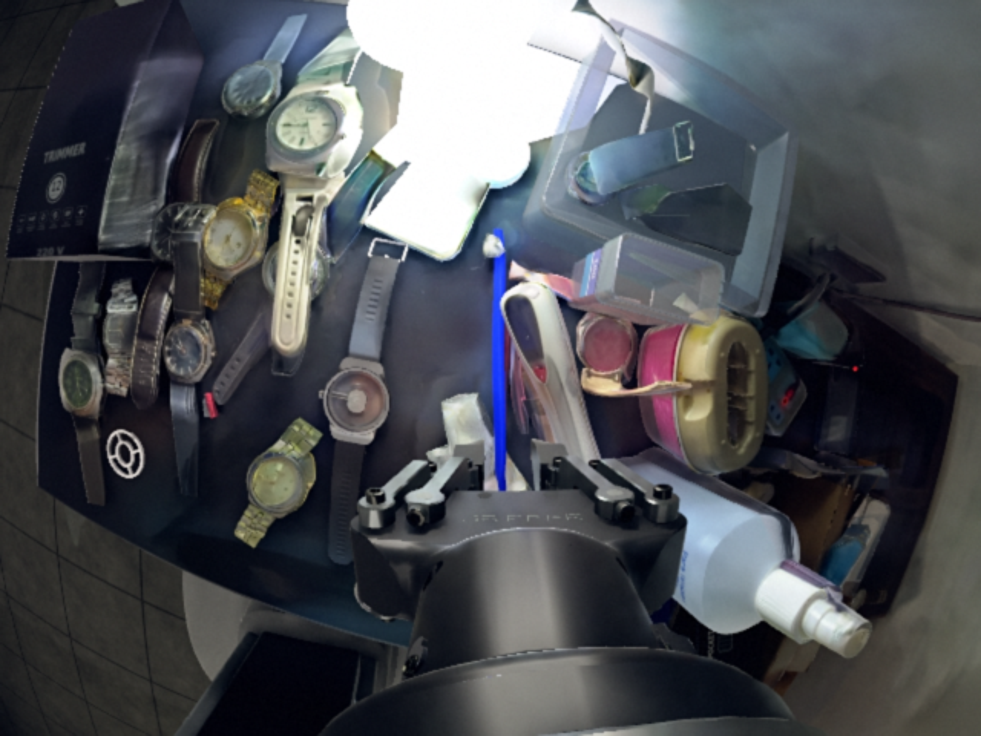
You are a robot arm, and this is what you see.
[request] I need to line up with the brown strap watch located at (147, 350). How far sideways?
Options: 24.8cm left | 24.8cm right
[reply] 24.8cm left
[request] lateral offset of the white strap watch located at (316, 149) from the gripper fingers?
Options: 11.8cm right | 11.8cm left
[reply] 11.8cm left
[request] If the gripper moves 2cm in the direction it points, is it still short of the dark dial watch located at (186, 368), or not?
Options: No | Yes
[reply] Yes
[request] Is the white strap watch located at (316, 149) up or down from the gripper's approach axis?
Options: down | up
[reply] up
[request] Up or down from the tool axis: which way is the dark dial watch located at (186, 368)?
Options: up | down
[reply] up
